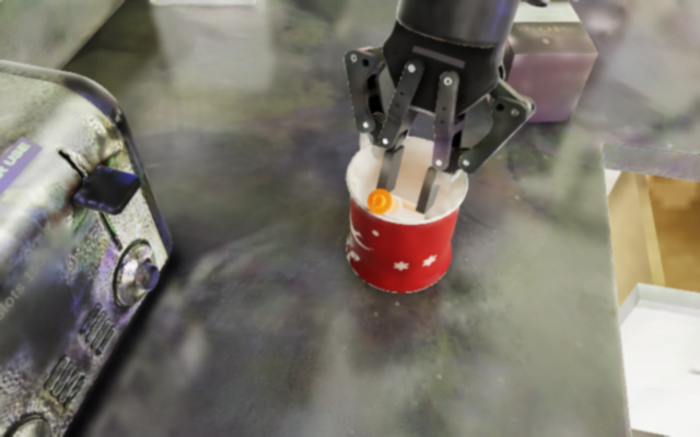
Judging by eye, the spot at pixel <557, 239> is 50.2 cm from the camera.
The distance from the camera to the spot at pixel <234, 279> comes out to 47.4 cm.
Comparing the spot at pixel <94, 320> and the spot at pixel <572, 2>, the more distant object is the spot at pixel <572, 2>.
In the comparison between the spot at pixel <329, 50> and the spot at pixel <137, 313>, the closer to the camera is the spot at pixel <137, 313>.
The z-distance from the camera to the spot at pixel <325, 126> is 60.1 cm.
